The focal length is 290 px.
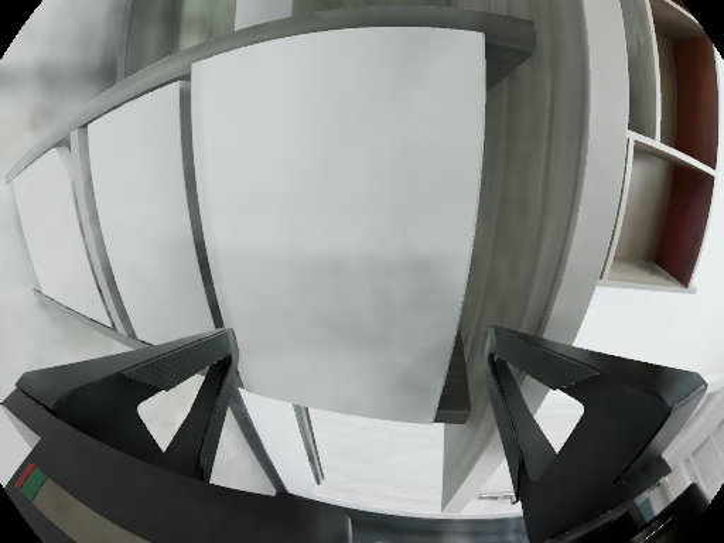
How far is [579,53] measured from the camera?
5.1 centimetres

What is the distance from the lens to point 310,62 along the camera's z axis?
0.09 metres

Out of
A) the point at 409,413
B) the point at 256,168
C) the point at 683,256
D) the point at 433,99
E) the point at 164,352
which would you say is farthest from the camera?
the point at 683,256

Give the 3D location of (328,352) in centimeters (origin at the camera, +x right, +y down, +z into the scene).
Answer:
(-1.7, 4.2, 14.3)

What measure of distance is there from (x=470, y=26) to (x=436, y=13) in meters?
0.01

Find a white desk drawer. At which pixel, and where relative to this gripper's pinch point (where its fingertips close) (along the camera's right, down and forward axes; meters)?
(388,184), offset (0.010, -0.061, 0.000)

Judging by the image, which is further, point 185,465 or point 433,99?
point 433,99

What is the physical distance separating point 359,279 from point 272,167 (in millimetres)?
59

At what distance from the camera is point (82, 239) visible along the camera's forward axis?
0.18 metres

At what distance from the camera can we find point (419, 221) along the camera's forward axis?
10.7 cm

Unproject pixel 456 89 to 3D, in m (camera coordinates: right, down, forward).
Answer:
(0.033, -0.064, 0.084)

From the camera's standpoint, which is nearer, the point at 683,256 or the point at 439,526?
the point at 683,256

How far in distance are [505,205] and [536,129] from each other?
0.177ft

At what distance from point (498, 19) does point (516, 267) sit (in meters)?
0.11

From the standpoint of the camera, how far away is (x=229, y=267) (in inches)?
5.26

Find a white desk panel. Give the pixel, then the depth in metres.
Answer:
(69,263), 0.202 metres

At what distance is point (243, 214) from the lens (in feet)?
0.39

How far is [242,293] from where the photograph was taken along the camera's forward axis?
5.45 inches

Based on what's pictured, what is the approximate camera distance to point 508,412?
0.261ft
